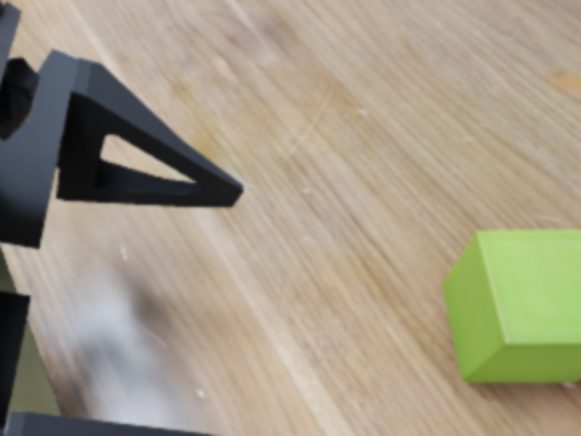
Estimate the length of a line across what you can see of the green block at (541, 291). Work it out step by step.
Real size ≈ 7.3 cm
Edges: (541, 229), (541, 381)
Size in the image = 381 - 229 = 152 px
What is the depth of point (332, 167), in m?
0.342
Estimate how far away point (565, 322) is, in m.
0.230
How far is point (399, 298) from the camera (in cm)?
29.7
